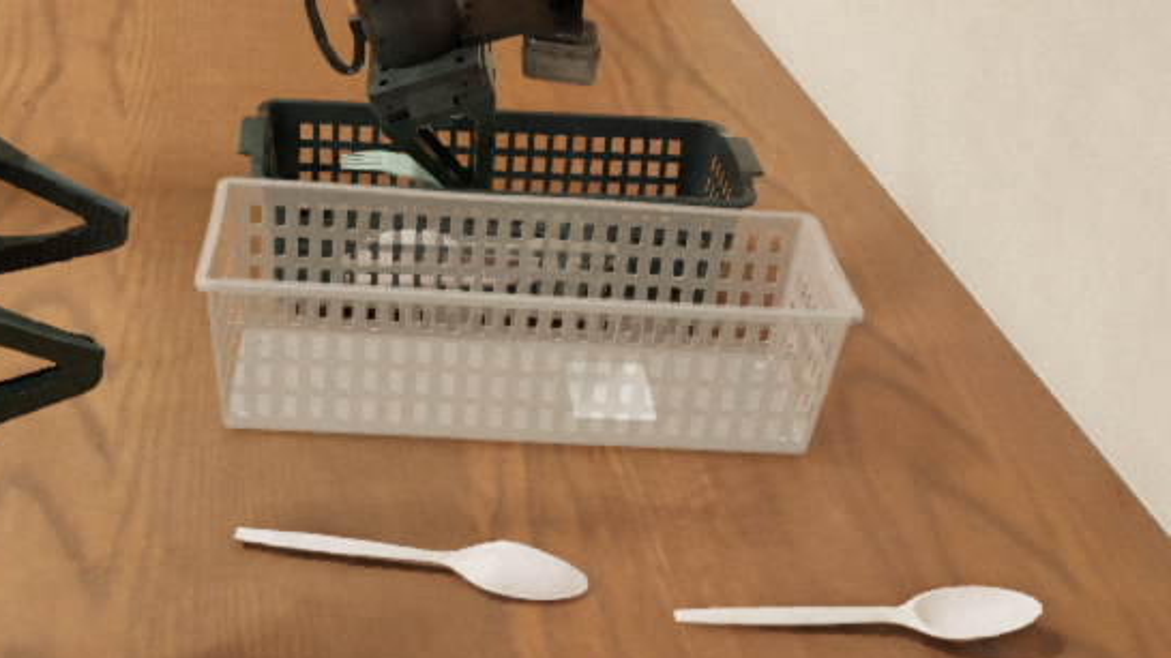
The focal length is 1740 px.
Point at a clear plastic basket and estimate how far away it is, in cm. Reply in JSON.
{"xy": [530, 371], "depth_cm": 89.2}
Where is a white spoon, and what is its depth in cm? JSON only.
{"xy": [931, 607], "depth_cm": 81.5}
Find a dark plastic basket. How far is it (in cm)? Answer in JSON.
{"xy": [256, 140], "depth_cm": 100.7}
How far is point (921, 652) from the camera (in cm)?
79.5
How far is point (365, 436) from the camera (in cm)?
91.6
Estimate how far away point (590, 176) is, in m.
1.101
